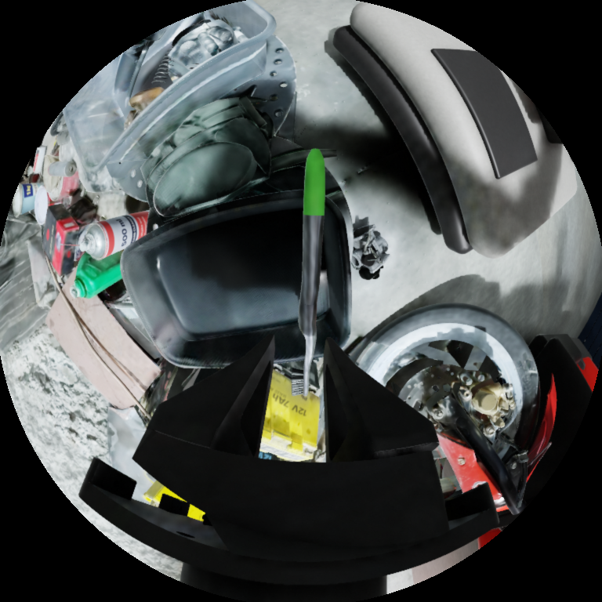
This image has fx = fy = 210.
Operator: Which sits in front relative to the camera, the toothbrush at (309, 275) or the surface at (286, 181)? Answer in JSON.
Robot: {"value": "toothbrush at (309, 275)"}
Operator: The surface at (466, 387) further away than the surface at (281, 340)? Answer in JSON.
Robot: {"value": true}
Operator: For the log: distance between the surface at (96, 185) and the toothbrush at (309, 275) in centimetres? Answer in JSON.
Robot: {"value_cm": 40}
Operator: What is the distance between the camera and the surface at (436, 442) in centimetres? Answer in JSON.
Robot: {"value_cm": 4}
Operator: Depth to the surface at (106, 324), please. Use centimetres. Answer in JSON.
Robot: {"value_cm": 33}
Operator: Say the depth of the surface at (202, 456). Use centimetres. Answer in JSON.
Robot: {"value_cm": 3}
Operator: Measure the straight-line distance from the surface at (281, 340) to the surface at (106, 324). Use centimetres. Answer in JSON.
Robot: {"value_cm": 44}
